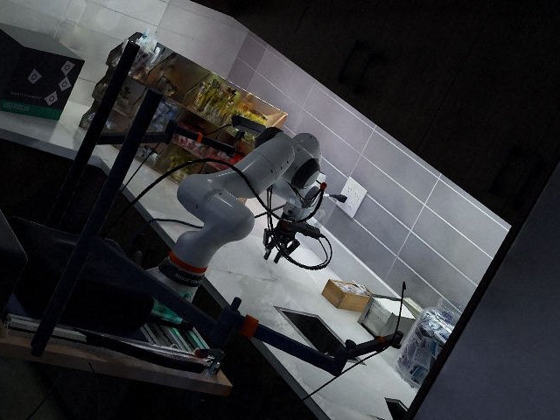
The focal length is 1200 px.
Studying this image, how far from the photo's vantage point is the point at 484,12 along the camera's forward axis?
361.3cm

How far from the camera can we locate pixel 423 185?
162.34 inches

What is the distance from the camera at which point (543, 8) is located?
11.273ft

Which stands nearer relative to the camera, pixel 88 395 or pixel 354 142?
pixel 88 395

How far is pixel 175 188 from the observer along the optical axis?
4.404 metres

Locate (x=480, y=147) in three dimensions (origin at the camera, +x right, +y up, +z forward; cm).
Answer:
(58.7, 18.3, 351.0)

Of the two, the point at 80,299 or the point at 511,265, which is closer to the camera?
the point at 511,265

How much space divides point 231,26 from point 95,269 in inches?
83.85

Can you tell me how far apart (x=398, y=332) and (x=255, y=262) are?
3.660 ft

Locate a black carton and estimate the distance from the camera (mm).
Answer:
(47, 66), 4322 mm

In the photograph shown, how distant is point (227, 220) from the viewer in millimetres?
3286

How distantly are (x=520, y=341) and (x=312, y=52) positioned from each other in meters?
1.794

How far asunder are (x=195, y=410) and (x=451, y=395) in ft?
3.408

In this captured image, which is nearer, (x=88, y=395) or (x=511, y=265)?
(x=511, y=265)

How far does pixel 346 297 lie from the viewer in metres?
3.997

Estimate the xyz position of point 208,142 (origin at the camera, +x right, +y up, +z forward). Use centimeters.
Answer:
(-23.0, 21.9, 386.7)

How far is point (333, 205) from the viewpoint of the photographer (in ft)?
14.645

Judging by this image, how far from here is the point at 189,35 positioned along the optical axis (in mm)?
4977
